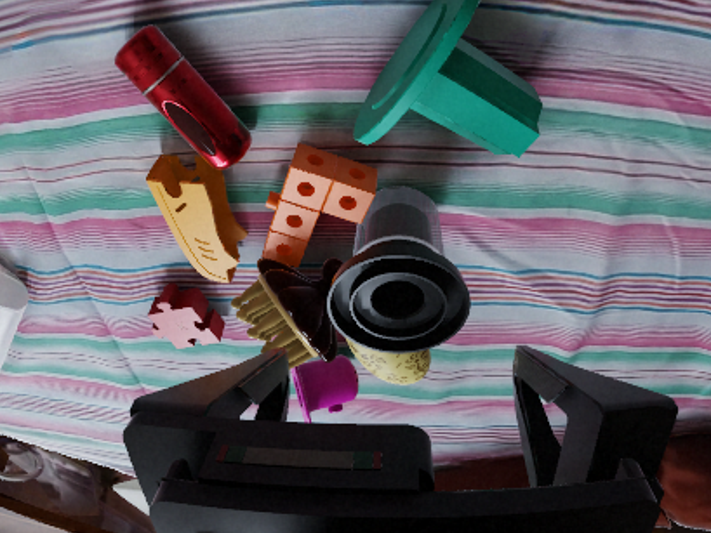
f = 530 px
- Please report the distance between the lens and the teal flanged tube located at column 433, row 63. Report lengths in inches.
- It's about 6.7 in away.
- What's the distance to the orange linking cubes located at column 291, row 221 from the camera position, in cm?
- Roughly 25.8 cm from the viewpoint.
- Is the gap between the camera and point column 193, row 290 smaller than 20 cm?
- no
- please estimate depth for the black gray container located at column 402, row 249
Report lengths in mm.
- The camera is 207 mm from the black gray container located at column 402, row 249.
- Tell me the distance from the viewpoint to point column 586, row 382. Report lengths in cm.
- It's 13.0 cm away.
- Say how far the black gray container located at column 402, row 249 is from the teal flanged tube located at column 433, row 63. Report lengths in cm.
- Roughly 7.3 cm.
